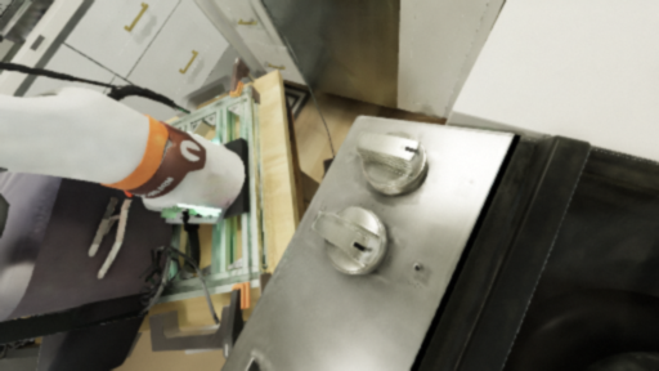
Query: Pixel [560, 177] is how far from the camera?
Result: 10.2 cm
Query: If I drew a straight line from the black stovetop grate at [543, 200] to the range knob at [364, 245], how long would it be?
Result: 9.7 cm
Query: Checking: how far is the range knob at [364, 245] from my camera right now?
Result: 11.8 cm
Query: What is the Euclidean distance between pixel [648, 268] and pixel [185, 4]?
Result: 158.6 cm
